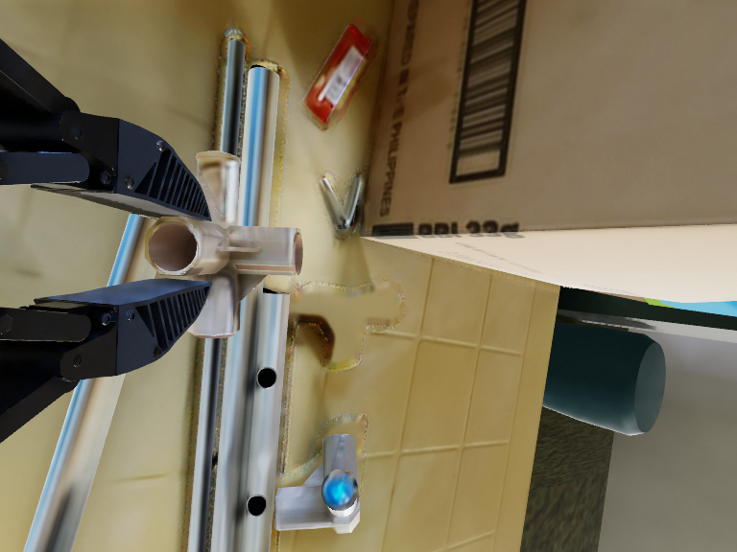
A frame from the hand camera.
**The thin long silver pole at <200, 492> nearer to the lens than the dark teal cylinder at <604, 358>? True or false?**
True

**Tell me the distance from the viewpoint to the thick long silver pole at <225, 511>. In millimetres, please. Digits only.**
241

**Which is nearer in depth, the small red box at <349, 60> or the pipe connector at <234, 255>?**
pipe connector

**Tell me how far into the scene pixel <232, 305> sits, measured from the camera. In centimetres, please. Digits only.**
20

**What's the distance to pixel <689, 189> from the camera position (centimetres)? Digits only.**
16

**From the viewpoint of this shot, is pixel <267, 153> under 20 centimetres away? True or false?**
False

